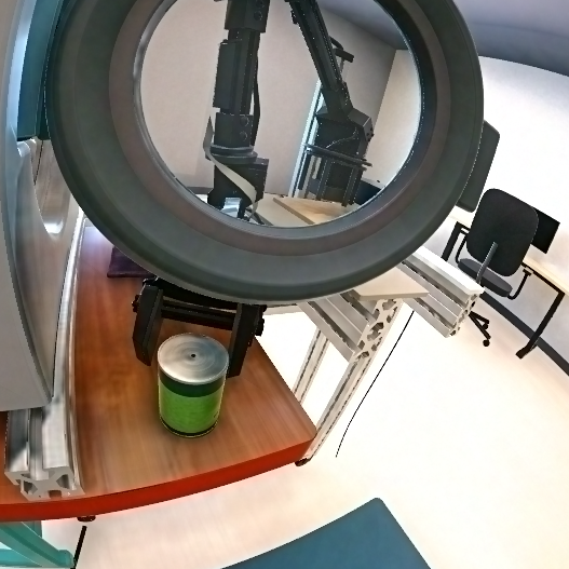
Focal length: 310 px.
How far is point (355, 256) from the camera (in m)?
0.160
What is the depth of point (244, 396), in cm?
24.2
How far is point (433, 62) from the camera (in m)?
0.104
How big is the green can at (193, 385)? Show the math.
Real size ≈ 7.0 cm
Endpoints: (193, 333), (193, 438)
Size in the image = 438 - 333 = 105 px
